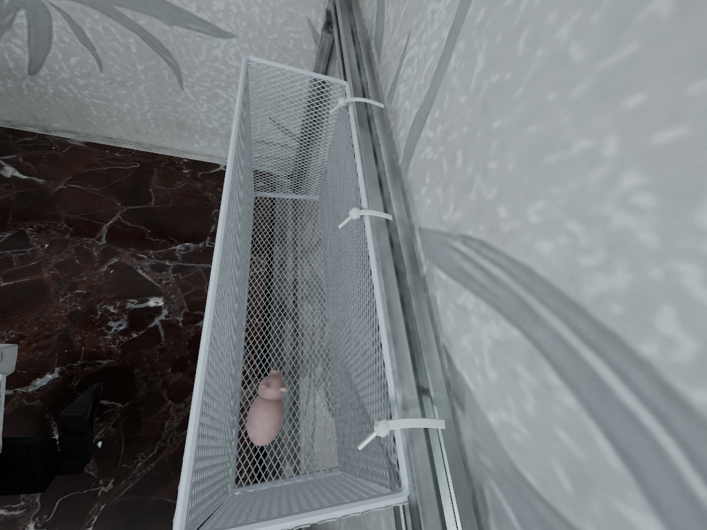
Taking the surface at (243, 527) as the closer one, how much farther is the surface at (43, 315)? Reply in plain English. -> Close to 319 millimeters.
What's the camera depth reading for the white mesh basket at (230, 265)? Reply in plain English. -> The depth is 223 millimeters.
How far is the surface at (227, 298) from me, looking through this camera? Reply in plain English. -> It's roughly 214 millimeters from the lens.
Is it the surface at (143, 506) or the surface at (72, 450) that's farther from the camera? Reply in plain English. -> I'd go with the surface at (143, 506).
